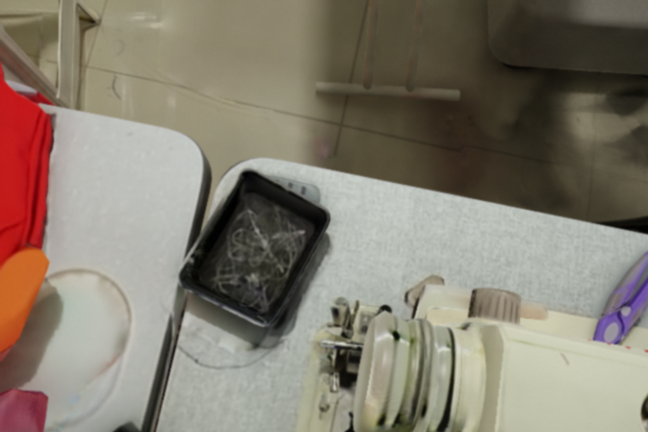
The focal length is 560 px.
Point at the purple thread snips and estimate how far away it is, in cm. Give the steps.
Pixel: (622, 322)
Edges: (614, 288), (645, 310)
Span in pixels = sqrt((645 - 614)^2 + (310 - 288)^2) = 38 px
Real span: about 3.4 cm
Distance = focal length * real span / span in pixels = 560 * 3.4 / 38 = 50.1 cm
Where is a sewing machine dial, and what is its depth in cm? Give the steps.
Pixel: (488, 300)
Edges: (470, 302), (520, 307)
Span in pixels = sqrt((520 - 470)^2 + (307 - 302)^2) = 50 px
Real span: about 3.5 cm
Distance = focal length * real span / span in pixels = 560 * 3.5 / 50 = 39.2 cm
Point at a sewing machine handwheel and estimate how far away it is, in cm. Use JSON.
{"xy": [393, 411], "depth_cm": 32.3}
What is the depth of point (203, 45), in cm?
131.3
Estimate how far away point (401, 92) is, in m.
1.315
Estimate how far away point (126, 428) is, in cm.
45.0
